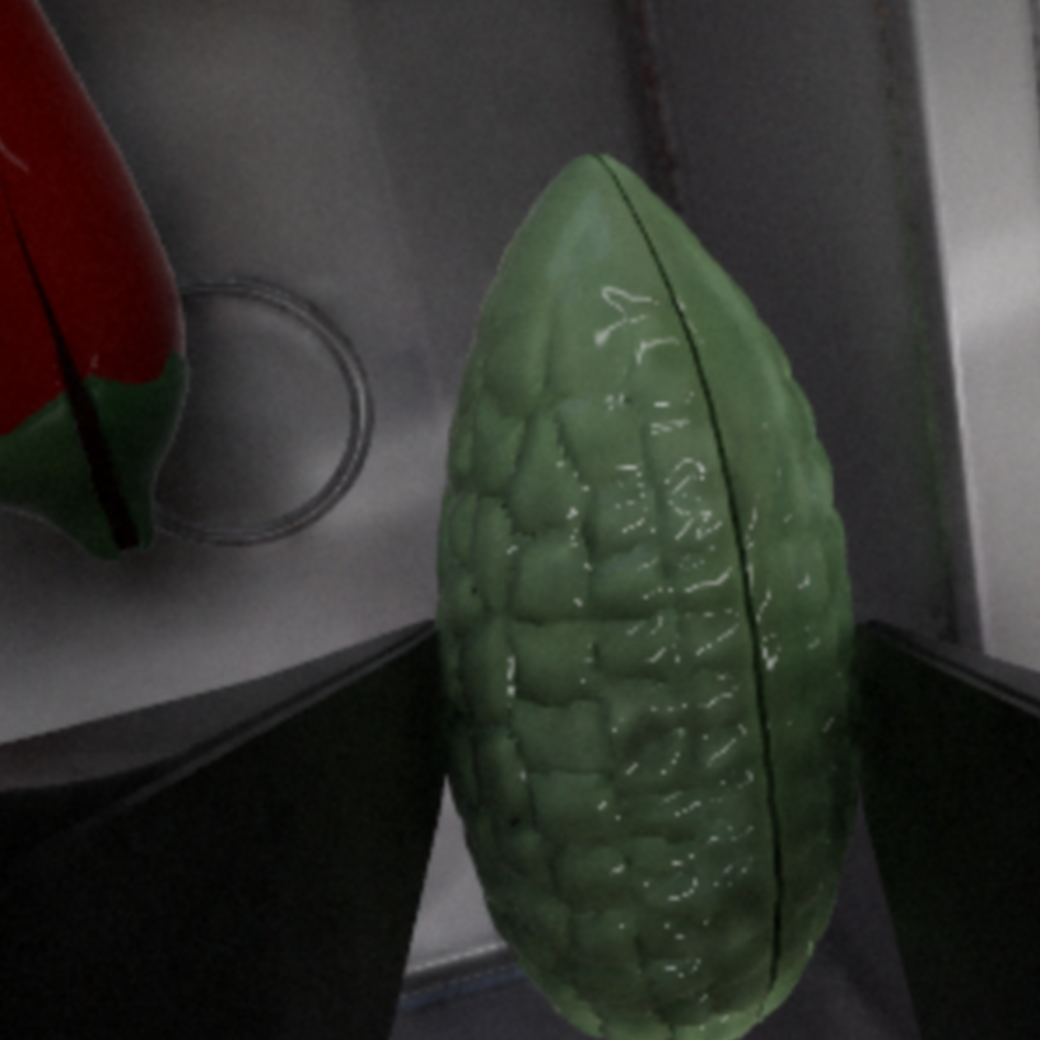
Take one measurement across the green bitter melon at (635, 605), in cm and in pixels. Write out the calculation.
Actual size ≈ 3.9 cm
Opposite edges: (434, 619), (850, 591)
Apparent size = sqrt((850 - 434)^2 + (619 - 591)^2) = 417 px
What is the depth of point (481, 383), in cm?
9.8
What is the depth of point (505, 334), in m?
0.095
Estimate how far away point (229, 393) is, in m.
0.157
